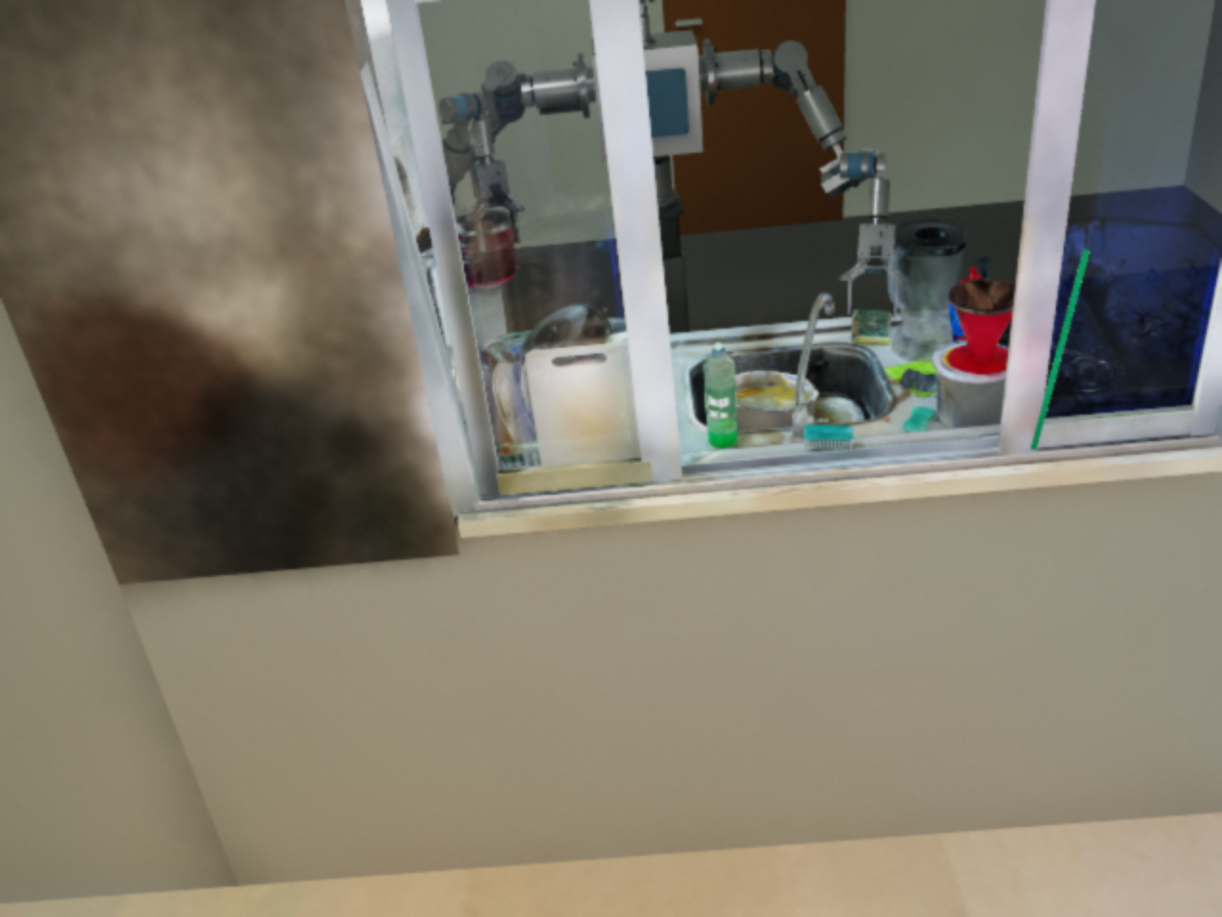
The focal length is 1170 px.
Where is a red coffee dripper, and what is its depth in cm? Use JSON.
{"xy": [978, 342], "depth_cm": 222.6}
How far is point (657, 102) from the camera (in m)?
3.031
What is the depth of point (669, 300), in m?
3.351
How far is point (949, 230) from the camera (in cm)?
250.7
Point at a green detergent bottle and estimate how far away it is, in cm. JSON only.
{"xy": [722, 377], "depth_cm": 225.0}
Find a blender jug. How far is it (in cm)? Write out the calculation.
Pixel: (930, 287)
Opposite edges: (912, 358), (931, 217)
Size in pixels = √((931 − 912)² + (358 − 217)²) = 142 px
Real size ≈ 31.0 cm
Distance from the camera = focal length × real size ÷ size in pixels = 1170 × 31.0 ÷ 142 = 255.4 cm
